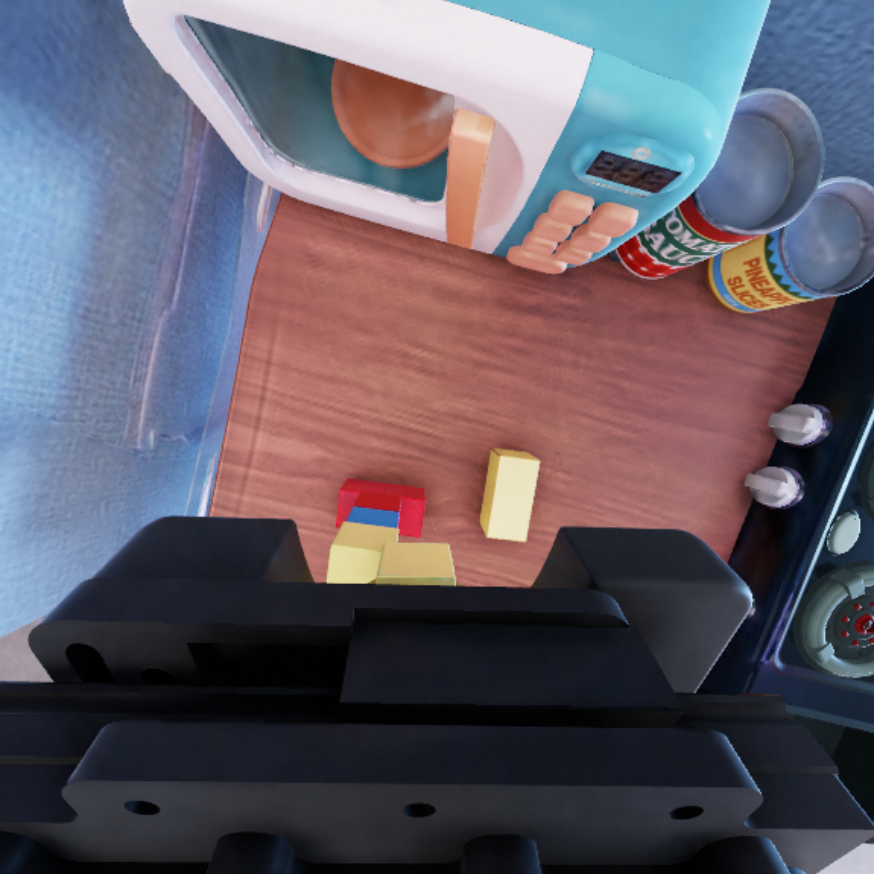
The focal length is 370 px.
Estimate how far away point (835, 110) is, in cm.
20.8
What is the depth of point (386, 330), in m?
0.271
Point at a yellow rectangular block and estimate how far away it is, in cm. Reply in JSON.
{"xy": [520, 484], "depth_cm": 26.1}
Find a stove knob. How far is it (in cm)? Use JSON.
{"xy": [765, 490], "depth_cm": 27.3}
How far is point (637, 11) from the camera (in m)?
0.111
